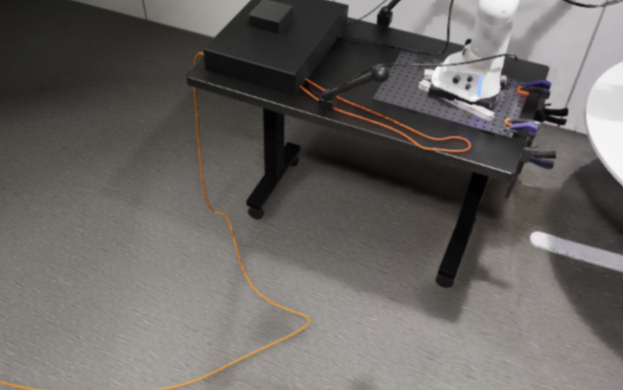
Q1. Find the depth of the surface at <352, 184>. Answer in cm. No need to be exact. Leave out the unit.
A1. 300

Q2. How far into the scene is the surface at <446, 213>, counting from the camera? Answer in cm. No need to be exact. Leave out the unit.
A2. 289

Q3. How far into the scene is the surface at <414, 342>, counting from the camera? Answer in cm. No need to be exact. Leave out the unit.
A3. 245

